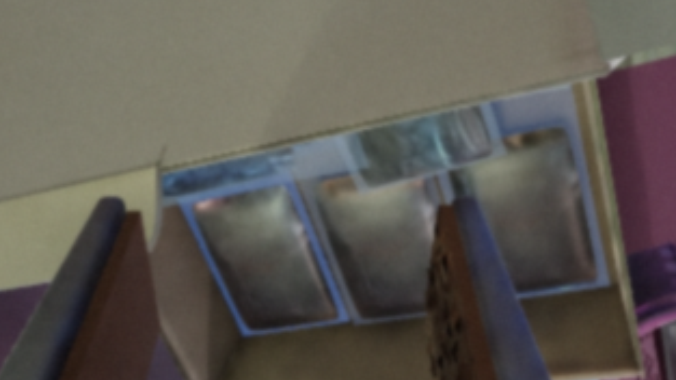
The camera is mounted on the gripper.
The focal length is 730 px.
The camera sees the surface at (182, 242) at a depth of 55.7 cm.
The range from the camera to the snack bag near (236, 238) is 54.1 cm.
In this image, the depth of the surface at (63, 33) is roughly 23.7 cm.
